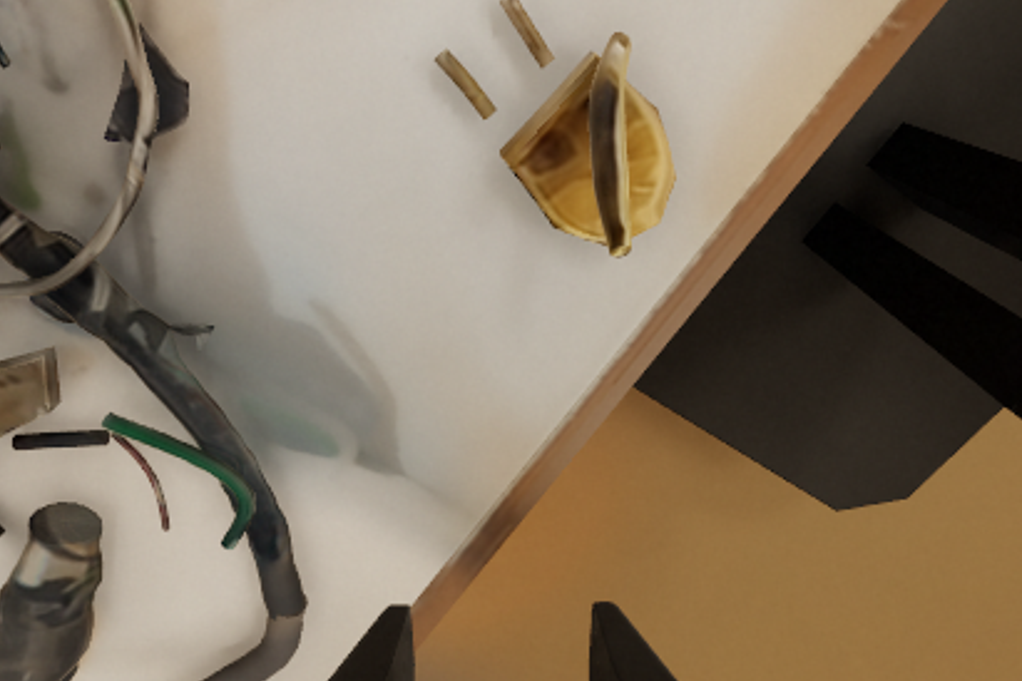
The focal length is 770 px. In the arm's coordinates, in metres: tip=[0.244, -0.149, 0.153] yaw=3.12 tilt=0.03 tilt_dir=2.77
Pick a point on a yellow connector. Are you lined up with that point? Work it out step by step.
Yellow connector: pixel (565, 165)
Spot straight below the gripper: (490, 315)
Offset right in the image ≈ 0.019 m
Offset up in the image ≈ 0.043 m
Image right, in the arm's axes = (cos(yaw), sin(yaw)) = (cos(3.12), sin(3.12)) = (-1.000, 0.022)
Image up, in the arm's axes = (-sin(yaw), cos(yaw)) = (-0.022, -1.000)
Move = offset right · image right + offset up · image up = 0.019 · (-1.000, 0.022) + 0.043 · (-0.022, -1.000) = (-0.020, -0.043) m
Target = tip + move = (0.244, -0.149) + (-0.020, -0.043) = (0.224, -0.192) m
Length of the move = √((-0.020)² + (-0.043)²) = 0.047 m
Lined up (within 0.02 m)? 0.047 ≥ 0.02, so no
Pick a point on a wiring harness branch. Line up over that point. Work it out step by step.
Wiring harness branch: pixel (172, 388)
Spot straight below the gripper: (490, 315)
Offset right in the image ≈ -0.084 m
Offset up in the image ≈ -0.014 m
Image right, in the arm's axes = (cos(yaw), sin(yaw)) = (cos(3.12), sin(3.12)) = (-1.000, 0.022)
Image up, in the arm's axes = (-sin(yaw), cos(yaw)) = (-0.022, -1.000)
Move = offset right · image right + offset up · image up = -0.084 · (-1.000, 0.022) + (-0.014) · (-0.022, -1.000) = (0.084, 0.012) m
Target = tip + move = (0.244, -0.149) + (0.084, 0.012) = (0.328, -0.137) m
Length of the move = √(0.084² + 0.012²) = 0.085 m
Lined up before moving (within 0.02 m)? 0.085 ≥ 0.02, so no
